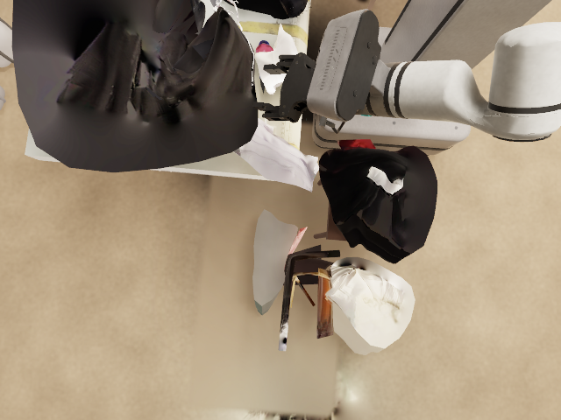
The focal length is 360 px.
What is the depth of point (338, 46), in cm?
32.5
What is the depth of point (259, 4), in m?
0.750
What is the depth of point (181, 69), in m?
0.663
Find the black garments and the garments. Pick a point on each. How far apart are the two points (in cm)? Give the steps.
Black garments: at (372, 209), depth ≈ 94.0 cm
Garments: at (71, 77), depth ≈ 56.1 cm
Offset across the image ≈ 60.1 cm
Depth offset = 94.0 - 56.1 = 37.9 cm
Distance = √(offset across the image² + depth offset²) = √(60.1² + 37.9²) = 71.1 cm
